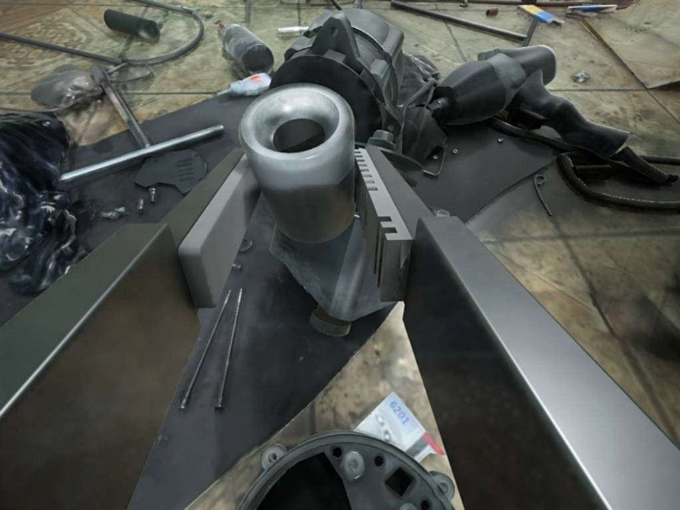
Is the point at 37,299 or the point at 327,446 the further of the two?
the point at 327,446

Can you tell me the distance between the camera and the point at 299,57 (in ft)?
0.994

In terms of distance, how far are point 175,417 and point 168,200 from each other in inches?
9.19

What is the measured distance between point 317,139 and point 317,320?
0.202m

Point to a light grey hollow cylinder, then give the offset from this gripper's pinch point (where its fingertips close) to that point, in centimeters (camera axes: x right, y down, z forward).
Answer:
(317, 131), offset (0.4, -0.6, -1.2)

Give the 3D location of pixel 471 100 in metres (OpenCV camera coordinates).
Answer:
(0.164, -0.192, 0.395)

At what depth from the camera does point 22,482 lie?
21mm

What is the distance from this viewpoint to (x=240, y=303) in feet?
0.982

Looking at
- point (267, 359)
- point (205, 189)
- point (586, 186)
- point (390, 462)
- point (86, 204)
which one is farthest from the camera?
point (586, 186)

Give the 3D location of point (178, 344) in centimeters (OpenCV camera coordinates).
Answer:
(-2.2, 1.2, 4.4)

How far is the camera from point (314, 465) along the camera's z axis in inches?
7.31

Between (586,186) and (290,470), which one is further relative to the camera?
(586,186)

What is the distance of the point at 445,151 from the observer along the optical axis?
0.427 metres

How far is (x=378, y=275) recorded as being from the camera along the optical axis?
0.055 metres

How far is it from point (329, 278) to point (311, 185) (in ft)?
0.393

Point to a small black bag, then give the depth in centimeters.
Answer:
(71, 220), 31.5 centimeters

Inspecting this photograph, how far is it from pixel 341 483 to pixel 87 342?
7.86 inches

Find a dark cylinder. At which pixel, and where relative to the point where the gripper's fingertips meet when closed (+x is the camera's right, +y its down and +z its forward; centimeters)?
(118, 24), offset (-37.6, -37.6, 45.7)

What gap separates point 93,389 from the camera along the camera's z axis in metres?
0.028

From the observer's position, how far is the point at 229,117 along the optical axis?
449 mm
